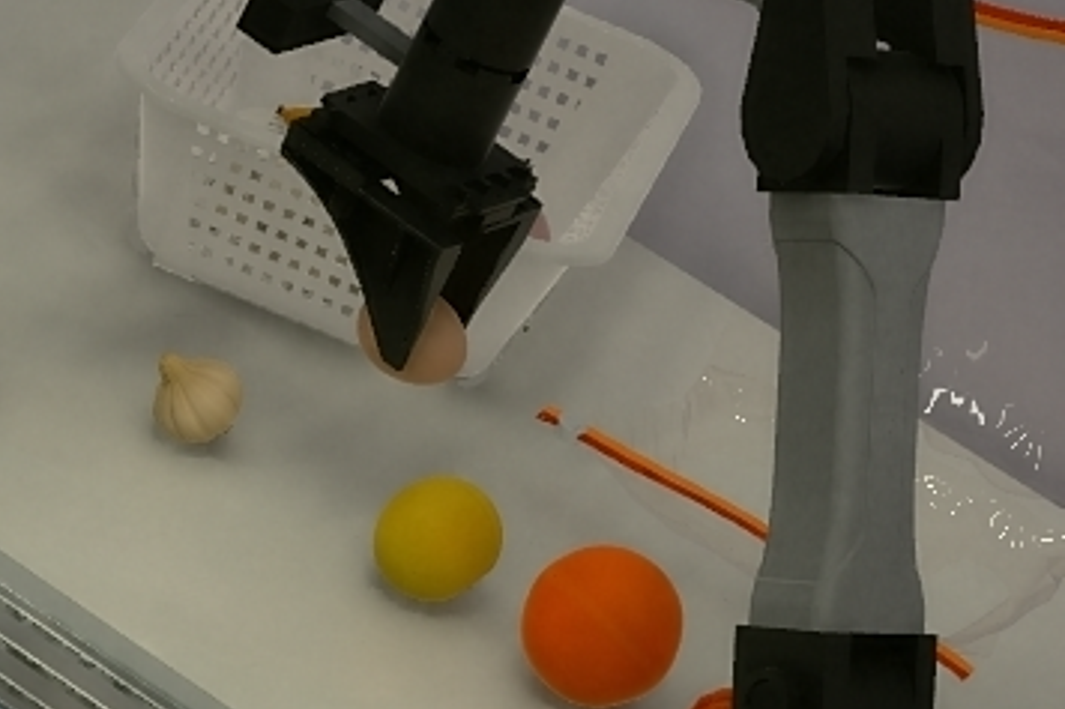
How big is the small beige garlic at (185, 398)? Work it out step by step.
Real size ≈ 4.2 cm
Opposite edges: (155, 394), (241, 406)
Size in pixels = √((241 − 155)² + (406 − 394)²) = 87 px
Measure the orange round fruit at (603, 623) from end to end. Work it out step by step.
Real size ≈ 7.7 cm
Opposite edges: (544, 683), (659, 568)
Size in pixels = √((659 − 544)² + (683 − 568)²) = 163 px
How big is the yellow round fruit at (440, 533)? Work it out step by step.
Real size ≈ 6.3 cm
Opposite edges: (391, 583), (484, 490)
Size in pixels = √((484 − 391)² + (583 − 490)²) = 132 px
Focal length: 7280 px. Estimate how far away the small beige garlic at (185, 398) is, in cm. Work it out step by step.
Distance = focal length × real size ÷ size in pixels = 7280 × 4.2 ÷ 87 = 351.4 cm
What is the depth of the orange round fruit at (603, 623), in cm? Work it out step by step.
Distance = focal length × real size ÷ size in pixels = 7280 × 7.7 ÷ 163 = 343.9 cm
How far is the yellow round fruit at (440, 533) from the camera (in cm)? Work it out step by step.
Distance = focal length × real size ÷ size in pixels = 7280 × 6.3 ÷ 132 = 347.5 cm
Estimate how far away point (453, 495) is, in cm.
347.9
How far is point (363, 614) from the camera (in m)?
3.471
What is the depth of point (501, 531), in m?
3.492
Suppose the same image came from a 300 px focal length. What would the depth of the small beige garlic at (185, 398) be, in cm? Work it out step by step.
Distance = focal length × real size ÷ size in pixels = 300 × 4.2 ÷ 87 = 14.5 cm
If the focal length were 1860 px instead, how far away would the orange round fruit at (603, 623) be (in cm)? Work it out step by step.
Distance = focal length × real size ÷ size in pixels = 1860 × 7.7 ÷ 163 = 87.9 cm
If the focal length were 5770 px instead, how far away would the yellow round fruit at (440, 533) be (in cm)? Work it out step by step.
Distance = focal length × real size ÷ size in pixels = 5770 × 6.3 ÷ 132 = 275.4 cm
